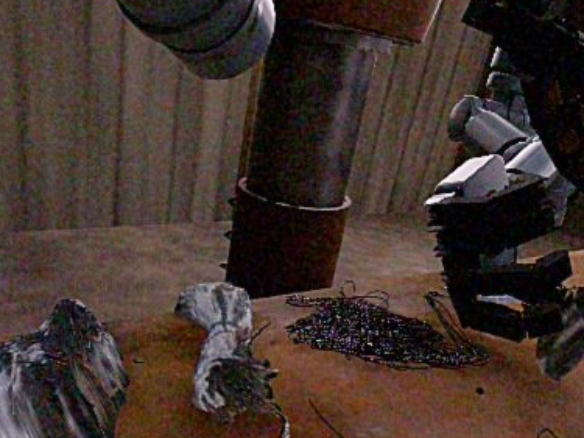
* **closer one (the spot at pixel <573, 78>, the spot at pixel <316, 142>):** The spot at pixel <573, 78>.
* **sensor-to-spot at pixel <195, 306> distance:** 405 mm.
* **the spot at pixel <248, 353> distance from viewpoint:** 370 mm.
